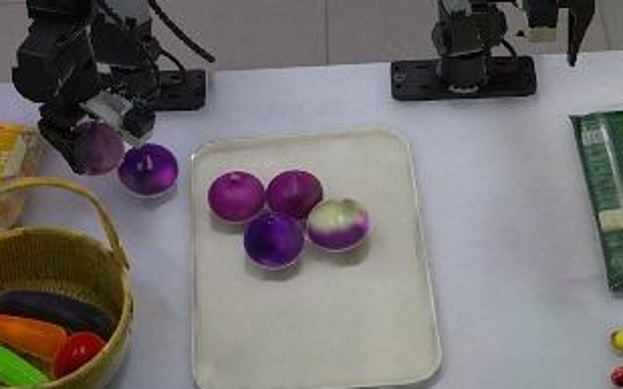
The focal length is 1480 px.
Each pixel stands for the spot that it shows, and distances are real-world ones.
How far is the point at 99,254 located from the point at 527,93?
64.1 centimetres

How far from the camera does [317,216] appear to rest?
6.135 feet

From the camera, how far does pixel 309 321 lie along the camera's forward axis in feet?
6.001

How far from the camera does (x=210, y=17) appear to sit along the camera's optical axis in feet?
10.964

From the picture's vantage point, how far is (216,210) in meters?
1.911

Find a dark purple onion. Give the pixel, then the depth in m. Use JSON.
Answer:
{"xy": [273, 232], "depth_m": 1.848}

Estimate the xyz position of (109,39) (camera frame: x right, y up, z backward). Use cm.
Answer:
(-27.0, 20.8, -198.0)

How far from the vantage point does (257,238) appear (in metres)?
1.853

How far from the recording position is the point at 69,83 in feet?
6.018

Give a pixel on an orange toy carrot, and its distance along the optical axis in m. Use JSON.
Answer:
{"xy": [21, 337], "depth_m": 1.781}

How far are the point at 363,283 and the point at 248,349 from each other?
0.566ft

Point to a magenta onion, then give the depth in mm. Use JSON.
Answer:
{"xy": [242, 192], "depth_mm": 1904}

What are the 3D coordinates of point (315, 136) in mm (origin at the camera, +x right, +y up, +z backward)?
(5, 80, -2027)

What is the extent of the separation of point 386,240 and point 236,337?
23.8 cm

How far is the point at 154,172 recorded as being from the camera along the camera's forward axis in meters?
1.942

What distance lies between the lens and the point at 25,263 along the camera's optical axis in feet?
6.156

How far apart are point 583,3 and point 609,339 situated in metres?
0.411
